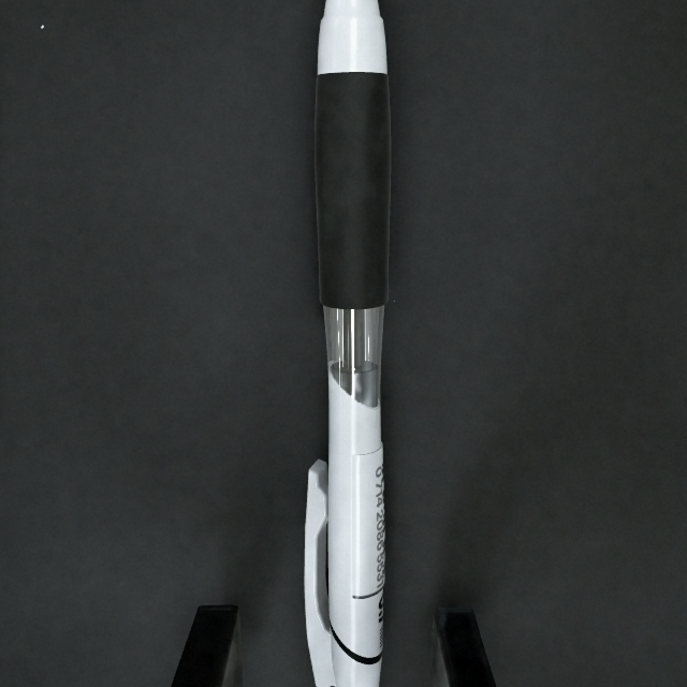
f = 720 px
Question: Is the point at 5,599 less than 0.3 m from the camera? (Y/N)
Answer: Y.

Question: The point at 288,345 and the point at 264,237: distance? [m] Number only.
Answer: 0.019

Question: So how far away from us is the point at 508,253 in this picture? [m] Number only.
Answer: 0.120

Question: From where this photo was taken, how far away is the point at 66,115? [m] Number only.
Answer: 0.114

